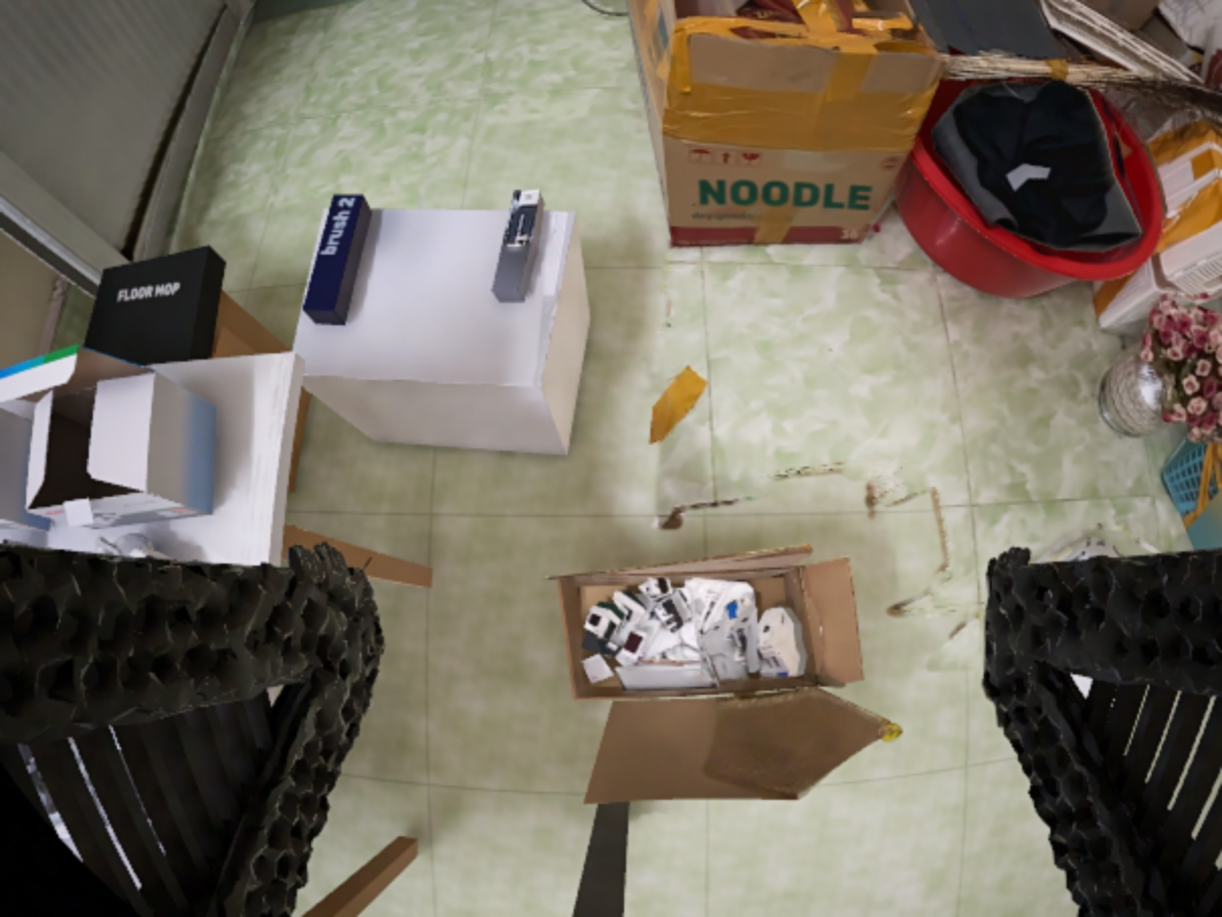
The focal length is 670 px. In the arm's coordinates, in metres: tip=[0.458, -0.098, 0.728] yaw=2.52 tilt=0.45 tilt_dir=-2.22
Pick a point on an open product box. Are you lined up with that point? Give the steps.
Open product box: pixel (97, 449)
Spot straight below the gripper: (644, 620)
Gap right in the picture ~ -0.326 m
Gap up in the picture ~ 0.079 m
Picture right, in the arm's axes = (cos(yaw), sin(yaw)) = (cos(2.52), sin(2.52)) = (-0.813, 0.582)
Picture up, in the arm's axes = (-sin(yaw), cos(yaw)) = (-0.582, -0.813)
Move = gap right * picture right + gap up * picture up = -0.326 * (-0.813, 0.582) + 0.079 * (-0.582, -0.813) = (0.219, -0.254) m
Target = tip + move = (0.458, -0.098) + (0.219, -0.254) = (0.677, -0.352) m
Length of the move = sqrt(0.219**2 + (-0.254)**2) = 0.335 m
Lined up (within 0.02 m)? 0.335 >= 0.02, so no
